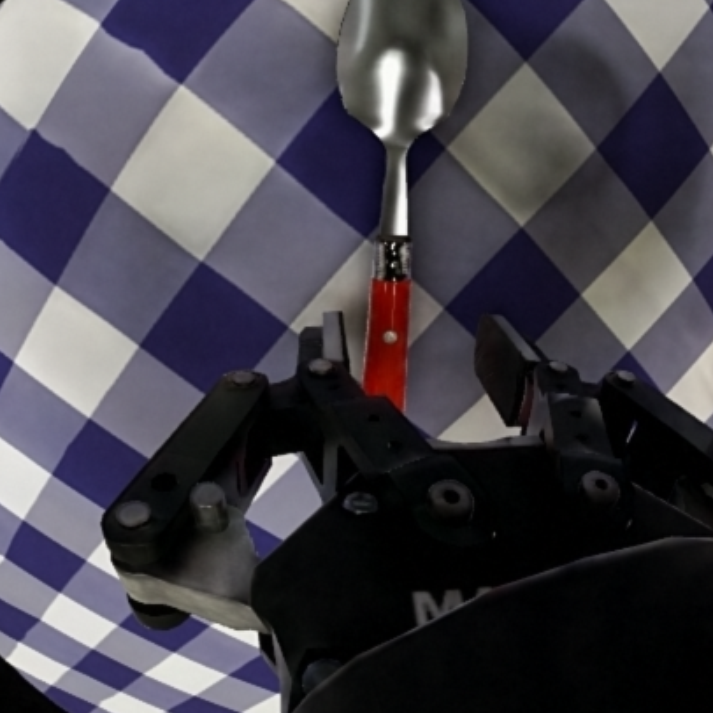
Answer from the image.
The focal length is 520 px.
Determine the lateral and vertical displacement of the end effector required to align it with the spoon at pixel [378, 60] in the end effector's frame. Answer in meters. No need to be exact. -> It's 0.01 meters to the left and 0.09 meters up.
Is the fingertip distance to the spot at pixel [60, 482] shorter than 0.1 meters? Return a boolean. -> False
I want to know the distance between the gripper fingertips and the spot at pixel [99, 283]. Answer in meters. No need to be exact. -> 0.11 meters.
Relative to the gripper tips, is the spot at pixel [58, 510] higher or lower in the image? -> The spot at pixel [58, 510] is lower in the image.
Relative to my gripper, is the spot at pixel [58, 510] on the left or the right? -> Left.
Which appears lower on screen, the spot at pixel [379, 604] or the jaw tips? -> In the shot, the spot at pixel [379, 604] appears lower than the jaw tips.
